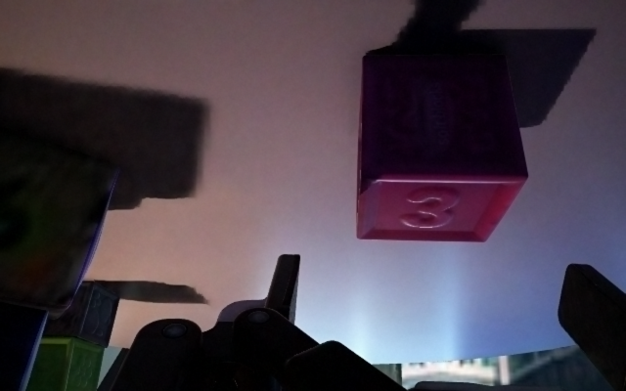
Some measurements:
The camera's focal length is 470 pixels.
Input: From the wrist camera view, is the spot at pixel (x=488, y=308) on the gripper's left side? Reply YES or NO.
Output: NO.
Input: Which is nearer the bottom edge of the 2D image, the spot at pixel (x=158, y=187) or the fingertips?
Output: The fingertips.
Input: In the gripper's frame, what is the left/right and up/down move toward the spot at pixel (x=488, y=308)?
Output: Right: 5.1 inches / down: 7.0 inches.
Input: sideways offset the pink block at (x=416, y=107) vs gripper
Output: Left: 0.1 inches.
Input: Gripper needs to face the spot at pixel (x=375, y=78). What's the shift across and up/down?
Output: Left: 0.7 inches / up: 2.5 inches.
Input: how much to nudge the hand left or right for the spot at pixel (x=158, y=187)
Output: Left: 5.4 inches.
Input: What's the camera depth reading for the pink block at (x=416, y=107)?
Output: Around 6.6 inches.
